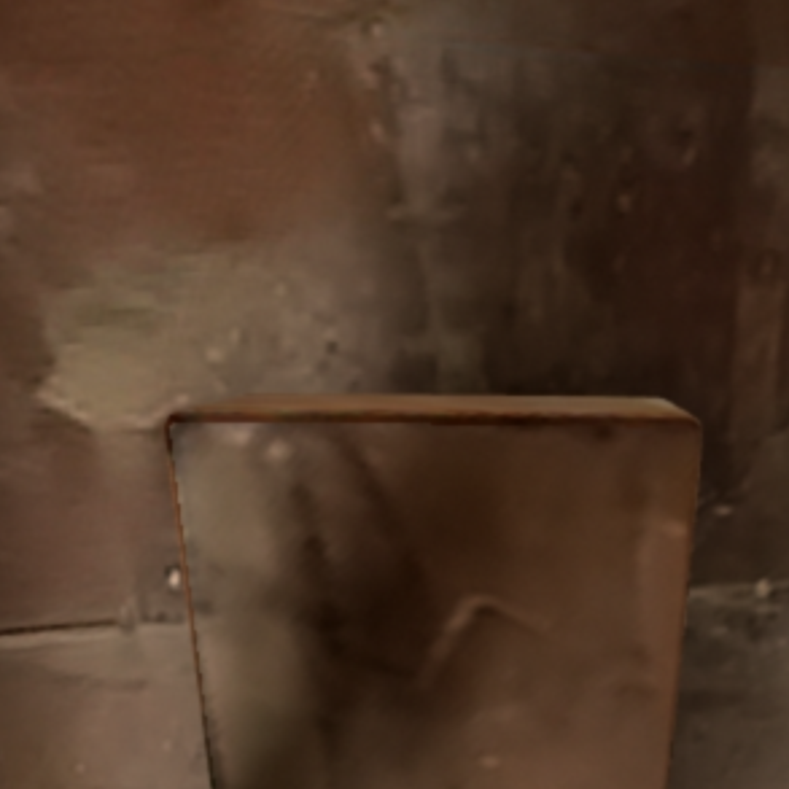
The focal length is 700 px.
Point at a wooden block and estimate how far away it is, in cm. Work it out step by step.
Location: (383, 615)
Edge pixels: (208, 767), (670, 767)
Size in the image = 670 - 208 = 462 px
Actual size ≈ 5.8 cm
Depth = focal length · actual size / size in the image = 700 · 5.8 / 462 = 8.8 cm
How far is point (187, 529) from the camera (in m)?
0.080
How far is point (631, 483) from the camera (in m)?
0.075
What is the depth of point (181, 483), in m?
0.079
